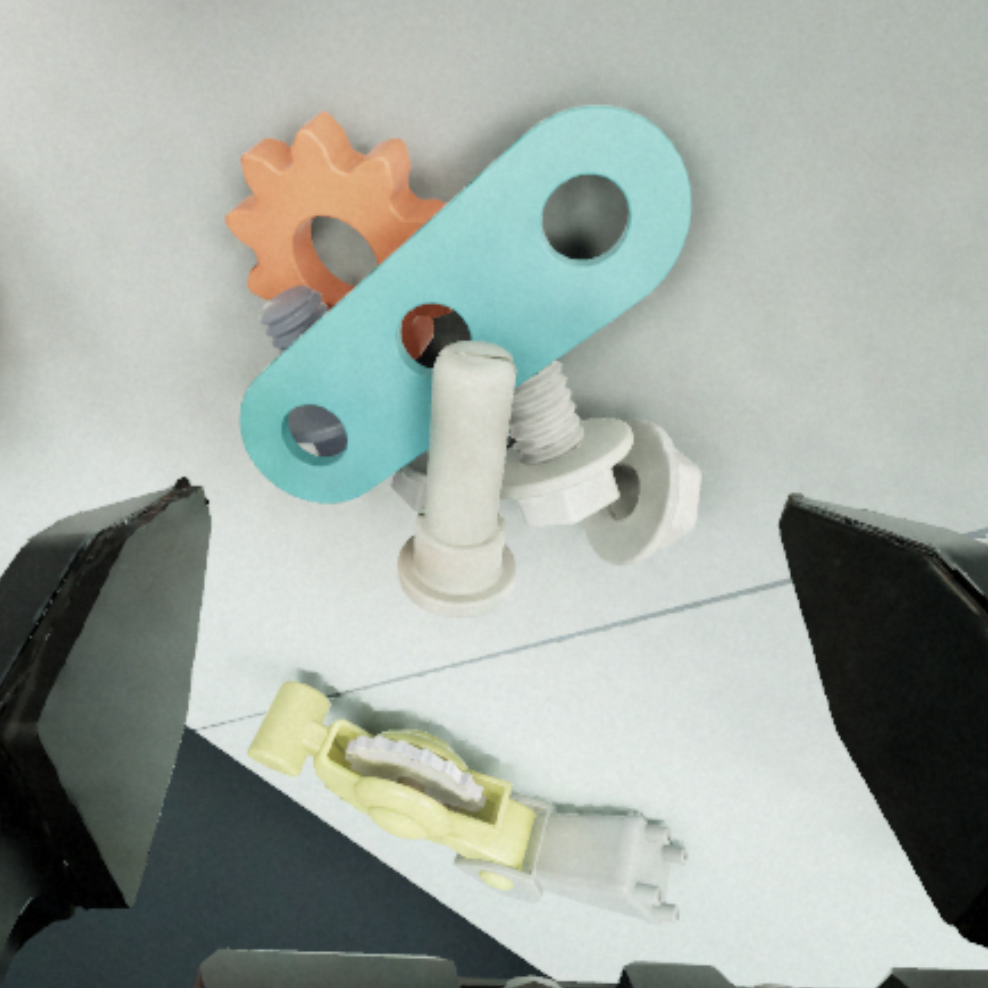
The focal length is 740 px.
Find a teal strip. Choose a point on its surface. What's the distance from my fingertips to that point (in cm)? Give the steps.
Where the fingertips would meet: at (489, 504), depth ≈ 10.5 cm
Teal strip: at (457, 250), depth ≈ 13.5 cm
Ahead = object depth - fingertip depth = 13.5 - 10.5 = 3.0 cm
Right of the fingertips ≈ -0.2 cm
Down from the fingertips ≈ -4.8 cm
Total distance = √(ahead² + right² + down²) = √(3.0² + (-0.2)² + (-4.8)²) = 5.7 cm
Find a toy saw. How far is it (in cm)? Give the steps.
Pixel: (621, 855)
Edges: (257, 731), (665, 892)
Size in the image = √((665 - 257)² + (892 - 731)²) = 439 px
Real size ≈ 18.3 cm
Distance from the camera = focal length × real size / size in the image = 740 × 18.3 / 439 = 30.8 cm
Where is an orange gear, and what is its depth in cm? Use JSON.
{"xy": [314, 176], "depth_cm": 14.6}
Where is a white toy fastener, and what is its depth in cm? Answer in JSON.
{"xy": [455, 580], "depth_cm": 16.1}
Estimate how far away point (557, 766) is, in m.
0.321
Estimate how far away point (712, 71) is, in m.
0.115
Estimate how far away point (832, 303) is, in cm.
13.2
